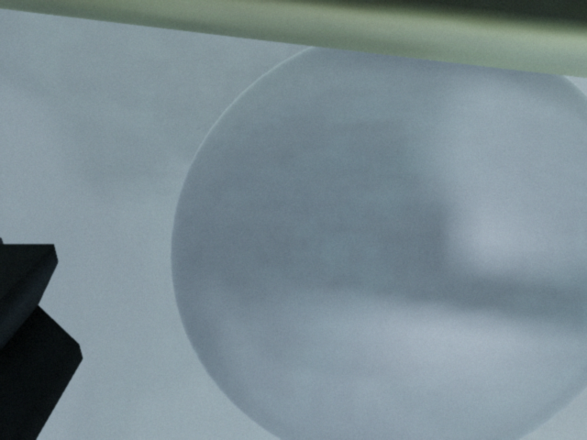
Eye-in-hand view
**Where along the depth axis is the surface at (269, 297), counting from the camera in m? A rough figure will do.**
I'd say 0.07 meters.

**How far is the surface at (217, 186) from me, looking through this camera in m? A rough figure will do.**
Around 0.06 meters.

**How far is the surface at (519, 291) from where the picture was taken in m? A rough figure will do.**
About 0.06 meters.

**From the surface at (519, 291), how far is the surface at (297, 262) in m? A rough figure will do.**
0.03 meters or so.

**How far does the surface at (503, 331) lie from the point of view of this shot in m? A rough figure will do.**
Close to 0.06 meters.

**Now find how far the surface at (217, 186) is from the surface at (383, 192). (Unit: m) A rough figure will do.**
Looks like 0.02 meters.

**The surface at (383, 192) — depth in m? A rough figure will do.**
0.06 meters from the camera.

